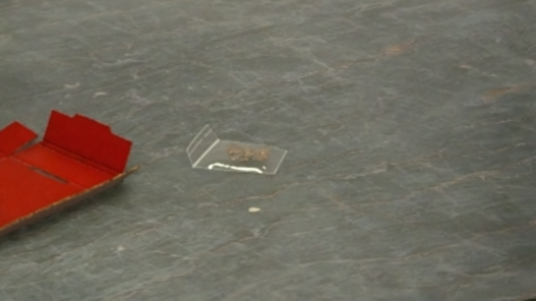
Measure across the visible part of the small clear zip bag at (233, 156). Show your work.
Actual size: about 5.7 cm
Opposite edges: (191, 143), (275, 170)
Size in pixels = sqrt((275 - 191)^2 + (170 - 143)^2) = 88 px
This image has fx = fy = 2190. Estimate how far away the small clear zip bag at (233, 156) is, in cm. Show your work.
Depth = focal length * actual size / size in pixels = 2190 * 5.7 / 88 = 141.9 cm
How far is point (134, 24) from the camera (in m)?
1.63
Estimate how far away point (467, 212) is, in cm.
134.4
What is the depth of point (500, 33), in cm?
162.9
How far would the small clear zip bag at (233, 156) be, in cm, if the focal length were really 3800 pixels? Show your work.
Depth = focal length * actual size / size in pixels = 3800 * 5.7 / 88 = 246.1 cm
